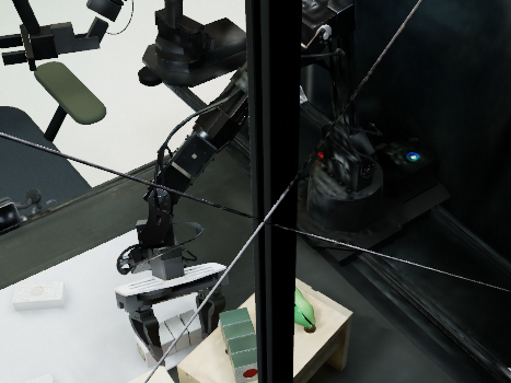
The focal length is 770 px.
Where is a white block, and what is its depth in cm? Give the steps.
Pixel: (48, 290)
Opposite edges: (13, 298), (65, 294)
Span in pixels = sqrt((65 - 13)^2 + (298 - 294)^2) = 52 px
Physical span: about 7.3 cm
Depth = focal length * physical span / span in pixels = 770 * 7.3 / 52 = 108.1 cm
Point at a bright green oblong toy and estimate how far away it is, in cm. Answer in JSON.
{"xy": [309, 308], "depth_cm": 101.3}
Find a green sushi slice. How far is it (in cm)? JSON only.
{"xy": [241, 346], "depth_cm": 95.2}
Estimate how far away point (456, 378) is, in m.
1.136
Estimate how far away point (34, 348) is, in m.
1.114
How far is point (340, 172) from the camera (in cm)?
126.9
